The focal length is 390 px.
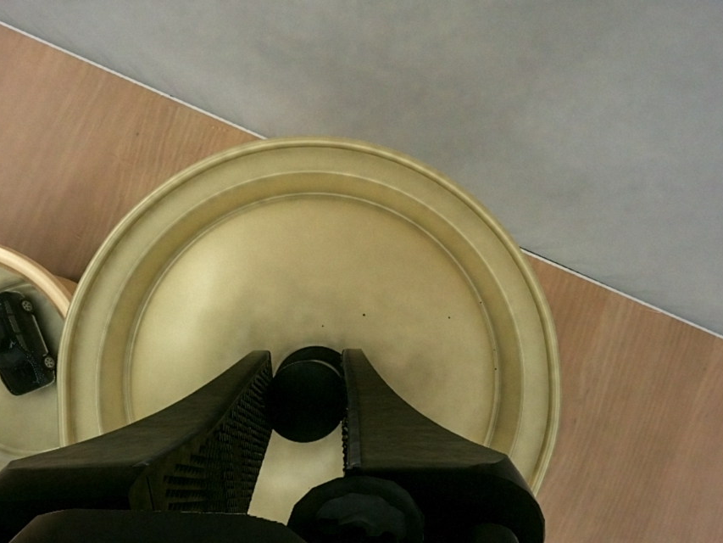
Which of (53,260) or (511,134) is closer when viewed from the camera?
(511,134)

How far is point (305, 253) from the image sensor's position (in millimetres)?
135

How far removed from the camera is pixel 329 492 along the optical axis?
0.126ft

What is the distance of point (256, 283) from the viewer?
0.13 m

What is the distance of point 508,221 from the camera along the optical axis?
24.5 centimetres

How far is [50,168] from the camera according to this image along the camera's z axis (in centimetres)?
27.7

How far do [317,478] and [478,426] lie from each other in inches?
2.28

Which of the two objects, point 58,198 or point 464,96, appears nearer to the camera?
point 464,96

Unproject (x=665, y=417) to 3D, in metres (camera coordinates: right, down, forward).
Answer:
(0.213, 0.102, 0.280)

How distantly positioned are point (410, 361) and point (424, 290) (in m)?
0.03

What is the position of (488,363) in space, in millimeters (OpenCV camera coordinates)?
(45, 33, 141)

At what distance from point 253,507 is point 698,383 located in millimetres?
313

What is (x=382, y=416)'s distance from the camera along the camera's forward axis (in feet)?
0.24

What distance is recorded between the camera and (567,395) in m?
0.28

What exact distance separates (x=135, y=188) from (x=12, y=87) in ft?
0.38

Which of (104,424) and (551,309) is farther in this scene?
(551,309)

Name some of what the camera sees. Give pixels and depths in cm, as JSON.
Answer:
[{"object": "black toy car", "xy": [15, 333], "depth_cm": 24.7}]

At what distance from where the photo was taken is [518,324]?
0.14 m
